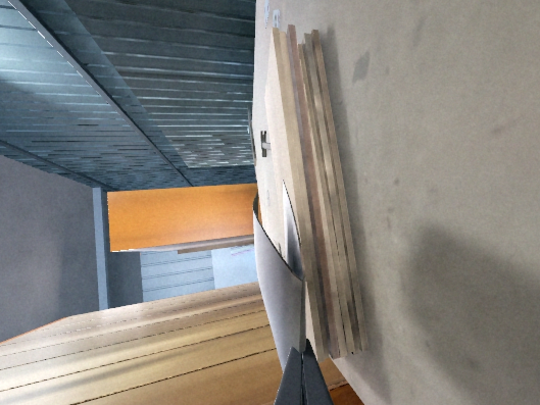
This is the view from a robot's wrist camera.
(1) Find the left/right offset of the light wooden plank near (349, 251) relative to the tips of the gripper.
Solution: 73 millimetres right.
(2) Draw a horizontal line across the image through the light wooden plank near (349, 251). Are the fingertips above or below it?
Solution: Below.
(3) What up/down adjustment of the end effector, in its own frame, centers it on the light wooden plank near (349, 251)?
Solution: 53 millimetres down.
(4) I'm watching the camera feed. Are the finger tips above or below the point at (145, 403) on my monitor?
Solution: Above.
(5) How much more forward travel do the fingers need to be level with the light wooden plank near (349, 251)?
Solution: Approximately 177 millimetres.
